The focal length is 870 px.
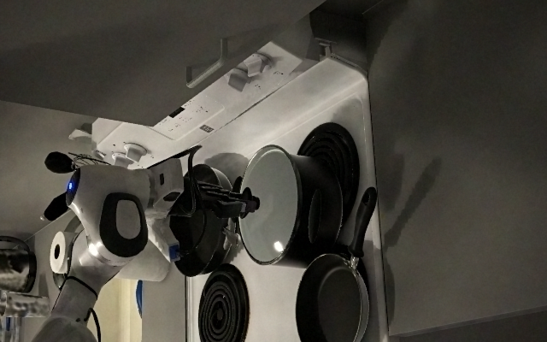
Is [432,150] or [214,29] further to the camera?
[432,150]

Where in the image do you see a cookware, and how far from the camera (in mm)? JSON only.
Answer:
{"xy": [275, 196], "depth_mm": 1643}

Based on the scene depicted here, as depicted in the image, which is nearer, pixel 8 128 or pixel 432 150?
pixel 432 150

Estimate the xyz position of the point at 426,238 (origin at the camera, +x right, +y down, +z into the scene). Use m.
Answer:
(0.260, 0.116, 1.491)

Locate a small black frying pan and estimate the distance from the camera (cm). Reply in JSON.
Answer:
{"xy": [342, 315], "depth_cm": 164.0}

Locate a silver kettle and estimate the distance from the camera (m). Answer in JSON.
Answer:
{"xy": [22, 280], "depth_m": 3.200}

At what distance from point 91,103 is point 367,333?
0.667m

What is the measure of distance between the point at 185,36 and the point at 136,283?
194.4cm

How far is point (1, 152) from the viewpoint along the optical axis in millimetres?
2420

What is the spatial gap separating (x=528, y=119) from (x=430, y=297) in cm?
34.2

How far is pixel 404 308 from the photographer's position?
59.56 inches

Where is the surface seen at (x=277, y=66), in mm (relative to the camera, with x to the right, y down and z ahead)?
(7, -197, 1643)

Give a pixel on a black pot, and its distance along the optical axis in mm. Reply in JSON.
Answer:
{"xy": [324, 217], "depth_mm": 1644}

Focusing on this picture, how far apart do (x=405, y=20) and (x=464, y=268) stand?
48.7cm

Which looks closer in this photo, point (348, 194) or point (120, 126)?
point (348, 194)

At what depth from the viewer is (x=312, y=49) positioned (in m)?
1.629

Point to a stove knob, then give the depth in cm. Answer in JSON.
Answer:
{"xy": [263, 63], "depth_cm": 162.3}

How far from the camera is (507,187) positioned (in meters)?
1.352

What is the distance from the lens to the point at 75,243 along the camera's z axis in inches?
60.71

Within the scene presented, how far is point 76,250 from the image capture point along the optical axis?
60.23 inches

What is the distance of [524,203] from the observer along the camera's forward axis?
132.0 centimetres

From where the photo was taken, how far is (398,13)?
64.37 inches
